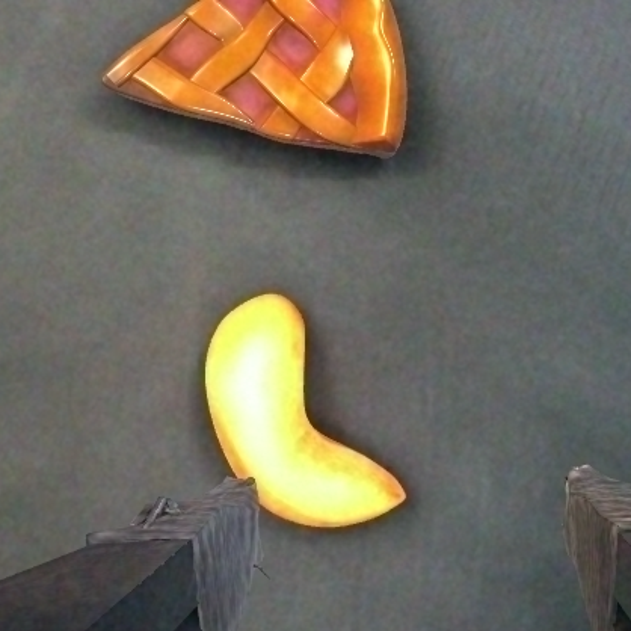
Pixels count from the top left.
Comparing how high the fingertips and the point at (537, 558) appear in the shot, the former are higher.
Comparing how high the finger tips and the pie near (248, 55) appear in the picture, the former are lower.
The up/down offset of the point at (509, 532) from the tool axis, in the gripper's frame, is 0.079 metres down.
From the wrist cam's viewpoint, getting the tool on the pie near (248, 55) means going up.
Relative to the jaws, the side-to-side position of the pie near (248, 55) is 0.042 metres to the left.
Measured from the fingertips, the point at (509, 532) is 0.124 metres away.
